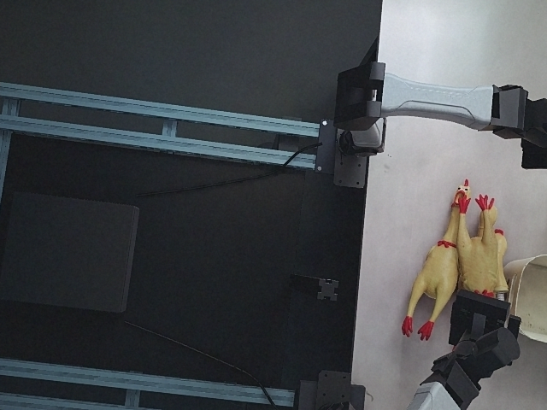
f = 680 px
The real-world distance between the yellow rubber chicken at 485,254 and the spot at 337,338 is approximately 0.69 metres.
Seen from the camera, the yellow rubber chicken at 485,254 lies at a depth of 1.44 metres.
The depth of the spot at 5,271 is 1.44 metres.
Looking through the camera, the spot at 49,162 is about 1.53 metres away.
